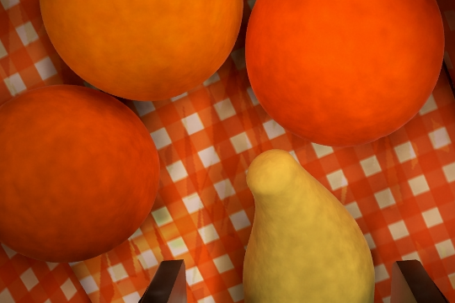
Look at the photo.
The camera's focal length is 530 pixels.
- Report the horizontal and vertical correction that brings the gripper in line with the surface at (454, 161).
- right 48 millimeters; up 33 millimeters
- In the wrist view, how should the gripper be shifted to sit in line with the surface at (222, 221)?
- left 20 millimeters; up 13 millimeters
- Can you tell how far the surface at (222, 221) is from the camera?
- around 161 millimeters
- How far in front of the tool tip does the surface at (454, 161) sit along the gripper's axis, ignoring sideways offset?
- around 11 millimeters
